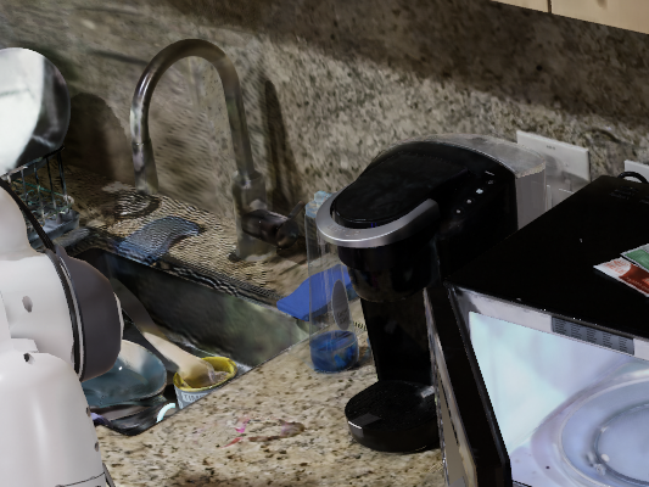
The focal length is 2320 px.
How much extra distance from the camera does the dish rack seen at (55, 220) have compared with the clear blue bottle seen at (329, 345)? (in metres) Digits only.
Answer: 0.54
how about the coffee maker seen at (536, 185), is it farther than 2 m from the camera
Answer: yes
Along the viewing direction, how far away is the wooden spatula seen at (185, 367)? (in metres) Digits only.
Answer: 3.12
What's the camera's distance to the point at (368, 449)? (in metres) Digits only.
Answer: 2.76
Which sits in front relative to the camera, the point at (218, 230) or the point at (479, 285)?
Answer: point at (479, 285)
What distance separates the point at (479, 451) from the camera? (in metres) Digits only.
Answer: 2.17
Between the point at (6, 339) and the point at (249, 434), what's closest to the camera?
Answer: point at (6, 339)
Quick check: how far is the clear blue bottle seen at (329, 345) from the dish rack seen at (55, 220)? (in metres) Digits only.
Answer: 0.70
